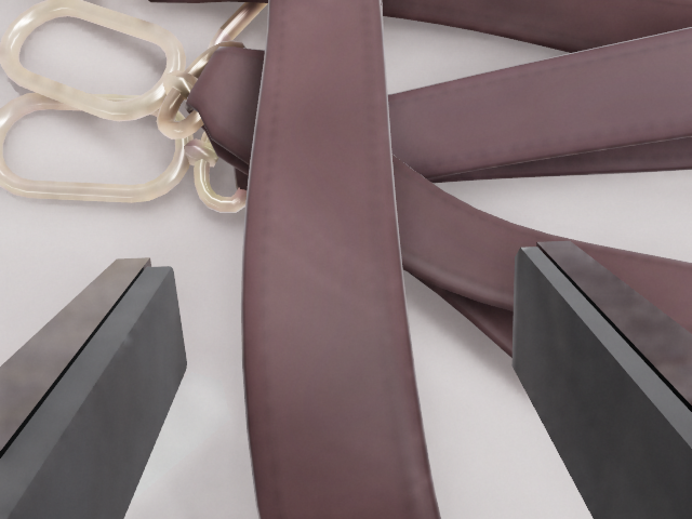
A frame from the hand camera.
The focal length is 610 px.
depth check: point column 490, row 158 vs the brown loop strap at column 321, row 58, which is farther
The farther one is point column 490, row 158.
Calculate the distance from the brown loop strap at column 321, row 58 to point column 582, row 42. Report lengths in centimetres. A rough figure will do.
Looks like 7cm.
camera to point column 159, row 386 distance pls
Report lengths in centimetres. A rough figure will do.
7cm or so.
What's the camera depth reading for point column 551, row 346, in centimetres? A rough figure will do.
The camera is 6cm from point column 551, row 346.
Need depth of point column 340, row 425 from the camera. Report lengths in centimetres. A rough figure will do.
I'd say 7cm.
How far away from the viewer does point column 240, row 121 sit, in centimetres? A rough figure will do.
Close to 11cm.
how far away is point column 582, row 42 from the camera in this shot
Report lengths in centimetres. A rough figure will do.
Roughly 14cm from the viewpoint.
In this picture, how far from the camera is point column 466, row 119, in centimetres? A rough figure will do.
I'd say 12cm.
